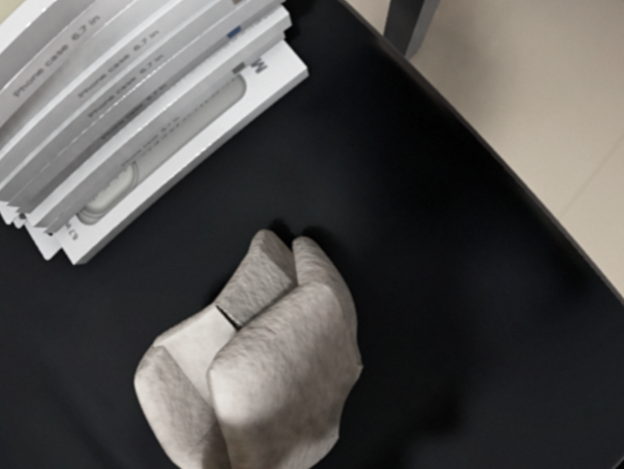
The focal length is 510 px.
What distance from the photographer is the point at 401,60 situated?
0.286 m

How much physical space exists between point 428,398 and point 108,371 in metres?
0.189

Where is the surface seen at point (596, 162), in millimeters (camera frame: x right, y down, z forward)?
(443, -105, 709)

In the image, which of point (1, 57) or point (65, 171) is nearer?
point (1, 57)

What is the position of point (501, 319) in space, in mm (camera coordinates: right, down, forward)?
(106, 50, 275)

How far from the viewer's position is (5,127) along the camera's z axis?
17.0cm

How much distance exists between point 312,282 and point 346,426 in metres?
0.121

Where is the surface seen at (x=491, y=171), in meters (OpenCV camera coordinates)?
(0.102, -0.035, 0.277)

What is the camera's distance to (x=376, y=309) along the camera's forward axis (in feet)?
0.915

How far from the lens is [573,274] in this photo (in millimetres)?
273

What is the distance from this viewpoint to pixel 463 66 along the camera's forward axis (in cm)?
72.0

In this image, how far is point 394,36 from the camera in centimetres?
62.9

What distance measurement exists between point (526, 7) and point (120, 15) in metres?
0.743

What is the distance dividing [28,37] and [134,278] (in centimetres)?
17.3

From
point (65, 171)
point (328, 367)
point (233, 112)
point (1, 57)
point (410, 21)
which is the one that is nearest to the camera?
point (1, 57)

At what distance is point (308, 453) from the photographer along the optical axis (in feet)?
0.651

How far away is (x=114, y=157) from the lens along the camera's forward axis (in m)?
0.245

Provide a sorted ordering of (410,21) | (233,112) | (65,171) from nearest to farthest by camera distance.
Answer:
(65,171)
(233,112)
(410,21)

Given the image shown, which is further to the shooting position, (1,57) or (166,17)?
(166,17)

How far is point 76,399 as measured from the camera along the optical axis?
29.0 cm

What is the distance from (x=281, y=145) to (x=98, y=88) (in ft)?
0.376

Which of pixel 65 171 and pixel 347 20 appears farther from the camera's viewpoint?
pixel 347 20

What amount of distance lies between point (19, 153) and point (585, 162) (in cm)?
75.8
